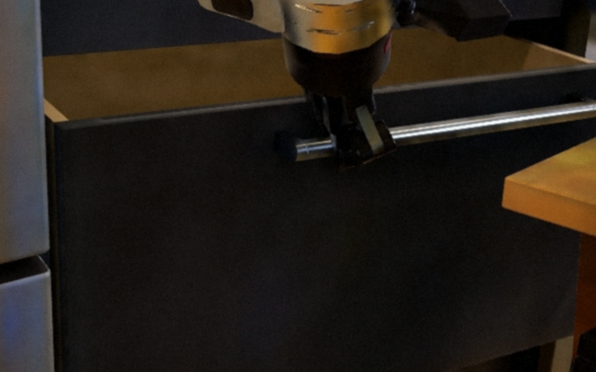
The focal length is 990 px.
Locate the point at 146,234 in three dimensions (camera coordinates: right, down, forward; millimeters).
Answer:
(-117, 37, 768)

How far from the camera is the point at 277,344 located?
875 millimetres

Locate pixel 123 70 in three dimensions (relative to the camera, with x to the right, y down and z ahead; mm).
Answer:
(-223, -148, 1267)

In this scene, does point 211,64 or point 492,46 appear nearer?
point 492,46

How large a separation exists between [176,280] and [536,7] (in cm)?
59.2

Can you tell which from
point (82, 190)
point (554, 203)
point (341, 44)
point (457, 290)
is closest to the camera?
point (554, 203)

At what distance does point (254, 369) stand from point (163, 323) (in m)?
0.110

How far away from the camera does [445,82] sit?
0.880 metres

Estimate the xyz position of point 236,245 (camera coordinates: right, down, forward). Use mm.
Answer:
(-51, 49, 815)

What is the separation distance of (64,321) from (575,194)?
1.321 ft

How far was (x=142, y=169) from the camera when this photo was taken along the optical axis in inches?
29.39

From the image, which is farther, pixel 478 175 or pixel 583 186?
pixel 478 175

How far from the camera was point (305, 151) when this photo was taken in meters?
0.773

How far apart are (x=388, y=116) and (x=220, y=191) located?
0.542 ft

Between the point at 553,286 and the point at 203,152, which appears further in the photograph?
the point at 553,286

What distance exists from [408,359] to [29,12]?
52.8 centimetres

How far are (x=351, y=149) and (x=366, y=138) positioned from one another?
0.047m

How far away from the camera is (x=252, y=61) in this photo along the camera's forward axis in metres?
1.361

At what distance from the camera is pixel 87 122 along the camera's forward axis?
721 millimetres

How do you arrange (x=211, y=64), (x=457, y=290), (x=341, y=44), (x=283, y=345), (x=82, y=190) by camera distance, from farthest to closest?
(x=211, y=64) > (x=457, y=290) > (x=283, y=345) > (x=82, y=190) > (x=341, y=44)

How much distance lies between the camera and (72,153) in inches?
28.06

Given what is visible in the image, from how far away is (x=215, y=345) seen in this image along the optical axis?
0.840 metres

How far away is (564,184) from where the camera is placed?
59.8cm
